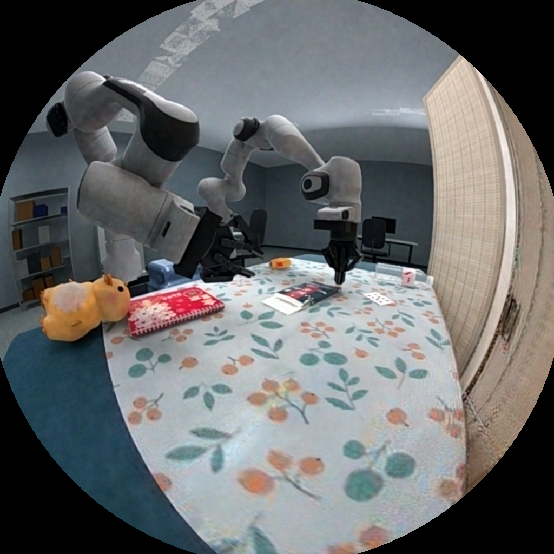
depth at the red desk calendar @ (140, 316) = 13in
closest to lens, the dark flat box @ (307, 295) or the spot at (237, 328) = the spot at (237, 328)
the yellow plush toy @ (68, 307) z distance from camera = 8in
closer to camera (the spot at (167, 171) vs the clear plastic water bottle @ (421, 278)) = the spot at (167, 171)
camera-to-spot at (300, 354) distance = 11in
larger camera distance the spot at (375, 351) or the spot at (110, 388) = the spot at (375, 351)
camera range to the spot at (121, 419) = 5in
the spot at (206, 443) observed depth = 5in
